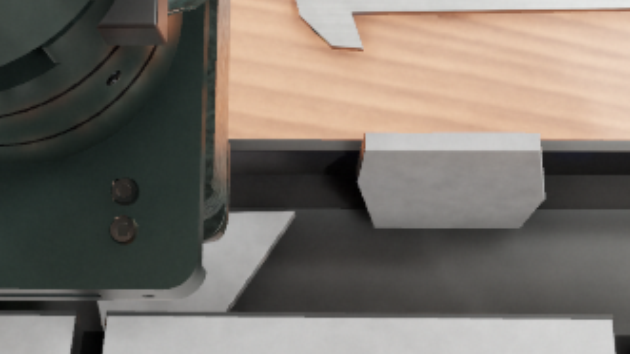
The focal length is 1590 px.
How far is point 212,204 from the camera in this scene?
0.299 meters

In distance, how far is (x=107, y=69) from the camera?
0.844ft

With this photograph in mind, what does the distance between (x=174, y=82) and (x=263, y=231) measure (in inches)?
4.42

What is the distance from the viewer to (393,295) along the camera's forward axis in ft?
1.291

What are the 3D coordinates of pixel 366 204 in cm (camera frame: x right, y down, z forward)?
(1.2, 0.7, 38.6)

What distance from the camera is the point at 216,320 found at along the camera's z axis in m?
0.332

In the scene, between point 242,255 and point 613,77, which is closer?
point 242,255

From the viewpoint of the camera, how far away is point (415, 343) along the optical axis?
0.327m

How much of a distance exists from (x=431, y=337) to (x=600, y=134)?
181 millimetres

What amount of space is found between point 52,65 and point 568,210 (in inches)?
7.41

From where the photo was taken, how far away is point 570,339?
0.326m

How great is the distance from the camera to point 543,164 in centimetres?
38.4

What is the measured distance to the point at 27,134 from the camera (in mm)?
265

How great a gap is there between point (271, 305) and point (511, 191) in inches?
2.61

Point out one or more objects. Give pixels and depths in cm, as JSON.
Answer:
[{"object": "light grey block", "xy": [431, 176], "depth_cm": 37.3}]

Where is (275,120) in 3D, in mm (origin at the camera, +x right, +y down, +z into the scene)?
(-12, -17, 496)
